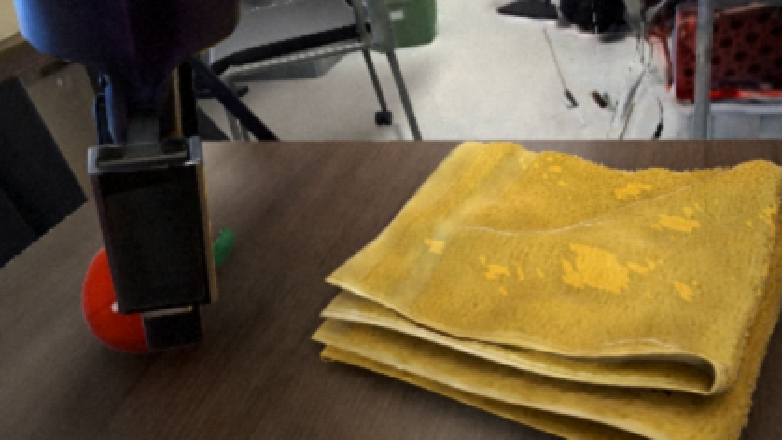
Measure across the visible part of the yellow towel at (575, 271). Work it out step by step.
Actual span ≈ 16.9 cm
Endpoints: (399, 211), (768, 337)
Span in the image = √((768 − 399)² + (337 − 211)²) = 390 px
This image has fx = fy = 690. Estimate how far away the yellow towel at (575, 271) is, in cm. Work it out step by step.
Depth = focal length × actual span ÷ span in the image = 690 × 16.9 ÷ 390 = 29.9 cm
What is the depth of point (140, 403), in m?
0.29
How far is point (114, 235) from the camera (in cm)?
20.6
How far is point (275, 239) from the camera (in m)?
0.39
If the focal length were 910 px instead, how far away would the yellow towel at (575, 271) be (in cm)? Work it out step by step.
Depth = focal length × actual span ÷ span in the image = 910 × 16.9 ÷ 390 = 39.4 cm
